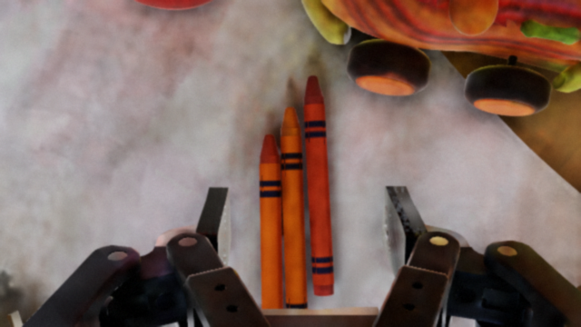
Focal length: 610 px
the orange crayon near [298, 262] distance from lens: 22.1 cm
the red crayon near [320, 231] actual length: 8.0 cm
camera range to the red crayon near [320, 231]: 22.1 cm
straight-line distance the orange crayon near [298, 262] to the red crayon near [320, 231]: 1.4 cm
